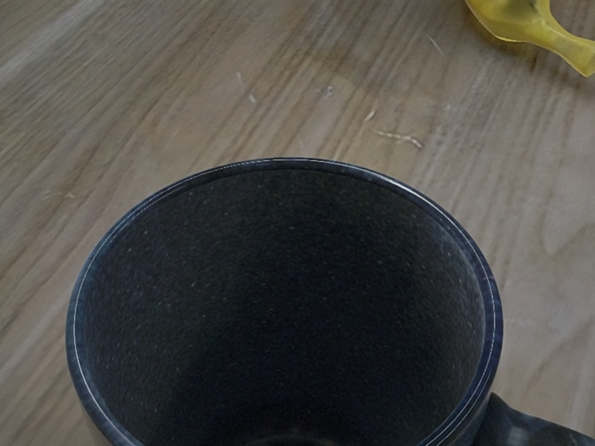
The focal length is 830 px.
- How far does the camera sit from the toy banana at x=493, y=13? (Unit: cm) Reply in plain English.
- Estimated at 38.8 cm.
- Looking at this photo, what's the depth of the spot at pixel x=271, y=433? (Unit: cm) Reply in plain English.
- The depth is 25.0 cm.
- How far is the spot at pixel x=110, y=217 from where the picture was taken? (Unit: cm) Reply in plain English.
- Depth: 32.0 cm.
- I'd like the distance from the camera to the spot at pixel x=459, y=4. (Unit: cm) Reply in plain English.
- Close to 42.7 cm.
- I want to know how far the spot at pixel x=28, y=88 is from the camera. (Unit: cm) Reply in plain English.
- Looks like 37.4 cm.
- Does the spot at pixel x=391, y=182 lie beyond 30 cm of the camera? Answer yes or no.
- no
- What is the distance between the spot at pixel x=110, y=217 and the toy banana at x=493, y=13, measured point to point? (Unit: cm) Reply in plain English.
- Roughly 20.2 cm in a straight line.
